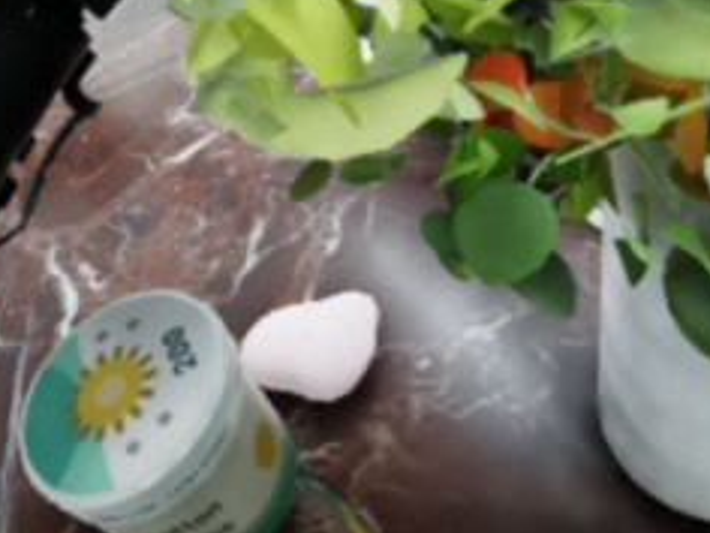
the surface at x=699, y=471 or the surface at x=377, y=389 farther away = surface at x=377, y=389
depth to the surface at x=392, y=134 (millimetres) = 84
depth at the surface at x=380, y=52 (millimetres) = 69
far object the surface at x=380, y=215 vs the surface at x=347, y=314 = surface at x=380, y=215
